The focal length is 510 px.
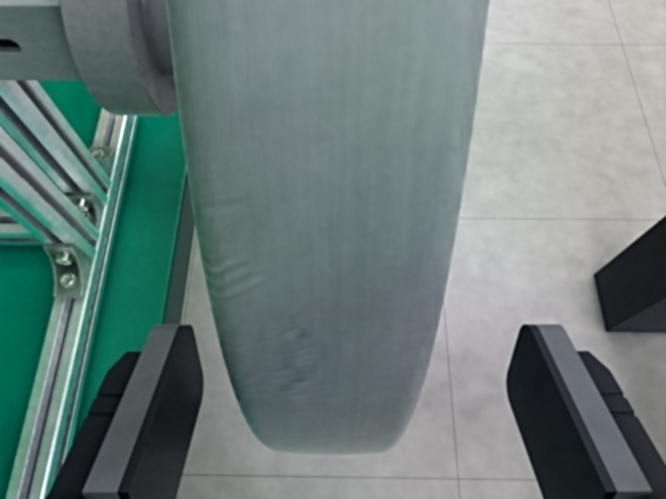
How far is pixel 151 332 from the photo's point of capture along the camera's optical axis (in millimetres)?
99

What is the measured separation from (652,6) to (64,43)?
6.315 feet

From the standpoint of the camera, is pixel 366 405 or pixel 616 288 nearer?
pixel 366 405

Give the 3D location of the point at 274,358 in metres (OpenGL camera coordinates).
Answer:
(-0.009, -0.017, -0.080)

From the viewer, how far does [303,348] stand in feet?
0.254

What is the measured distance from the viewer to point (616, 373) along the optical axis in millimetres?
1117

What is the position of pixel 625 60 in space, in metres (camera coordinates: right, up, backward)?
(0.864, 0.560, -1.505)

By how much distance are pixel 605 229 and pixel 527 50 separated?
0.609 metres

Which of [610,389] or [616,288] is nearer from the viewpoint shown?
[610,389]

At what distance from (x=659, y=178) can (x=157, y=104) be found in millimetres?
1475

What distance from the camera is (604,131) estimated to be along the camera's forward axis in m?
1.395

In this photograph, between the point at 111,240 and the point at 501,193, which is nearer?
the point at 111,240

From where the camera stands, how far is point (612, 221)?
1277 millimetres

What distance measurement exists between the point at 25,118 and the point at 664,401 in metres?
1.265

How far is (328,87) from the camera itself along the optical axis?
0.182 ft

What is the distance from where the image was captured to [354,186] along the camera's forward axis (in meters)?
0.061

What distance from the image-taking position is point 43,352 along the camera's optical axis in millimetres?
292
